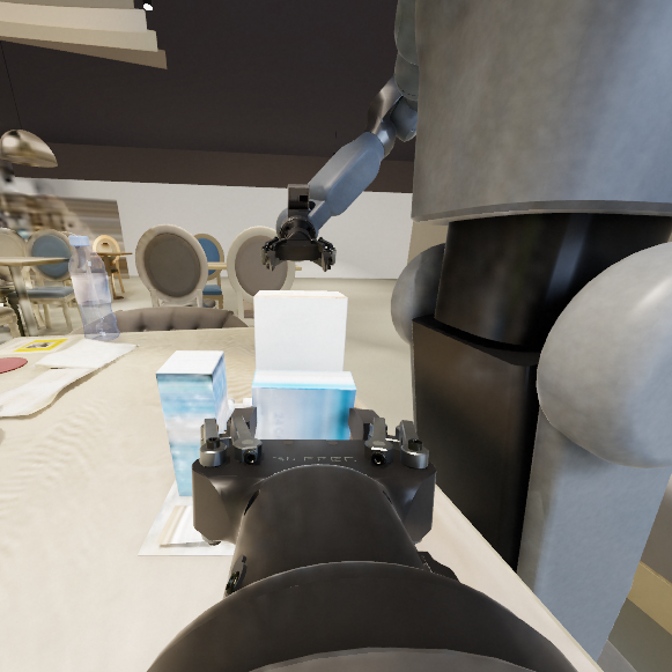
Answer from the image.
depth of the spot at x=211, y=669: 1 in.
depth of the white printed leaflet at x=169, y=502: 9 in.
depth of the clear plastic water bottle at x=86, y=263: 22 in.
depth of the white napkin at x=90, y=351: 20 in.
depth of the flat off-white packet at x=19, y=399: 13 in.
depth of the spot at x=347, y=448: 5 in.
